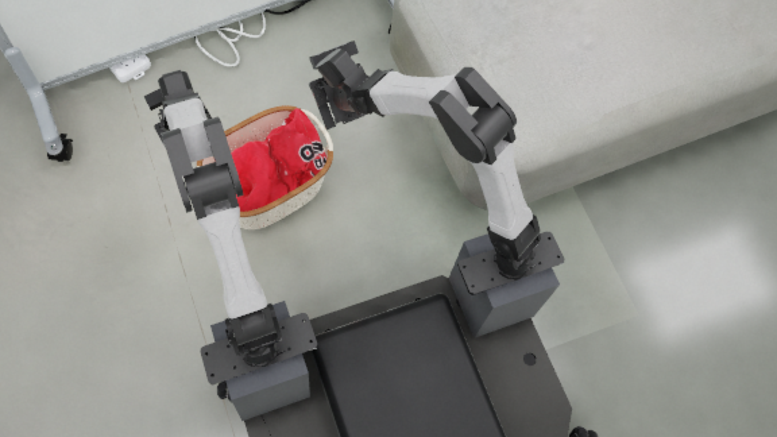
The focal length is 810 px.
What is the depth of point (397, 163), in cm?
205.9
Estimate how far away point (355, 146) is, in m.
2.074
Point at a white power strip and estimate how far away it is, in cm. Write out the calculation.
Position in the image: (136, 66)
Edges: (116, 75), (149, 63)
Span in the image = √((149 − 116)² + (75 − 63)²) = 35 px
Real span ≈ 9.0 cm
Distance from the camera = focal length × real span / span in the image = 810 × 9.0 / 35 = 208.3 cm
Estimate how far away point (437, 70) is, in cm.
181.4
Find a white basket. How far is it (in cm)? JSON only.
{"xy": [258, 216], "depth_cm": 185.1}
